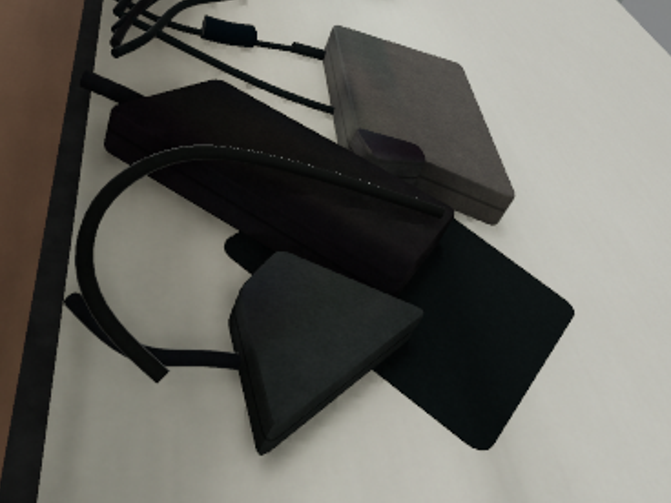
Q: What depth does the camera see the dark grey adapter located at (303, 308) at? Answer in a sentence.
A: The dark grey adapter located at (303, 308) has a depth from the camera of 0.303 metres.
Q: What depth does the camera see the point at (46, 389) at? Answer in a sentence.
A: The point at (46, 389) has a depth from the camera of 0.262 metres.
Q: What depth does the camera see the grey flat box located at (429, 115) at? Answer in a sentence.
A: The grey flat box located at (429, 115) has a depth from the camera of 0.479 metres.
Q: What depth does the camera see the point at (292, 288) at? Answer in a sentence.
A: The point at (292, 288) has a depth from the camera of 0.310 metres.
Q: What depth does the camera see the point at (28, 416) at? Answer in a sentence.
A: The point at (28, 416) has a depth from the camera of 0.252 metres.
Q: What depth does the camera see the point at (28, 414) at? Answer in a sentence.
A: The point at (28, 414) has a depth from the camera of 0.252 metres.
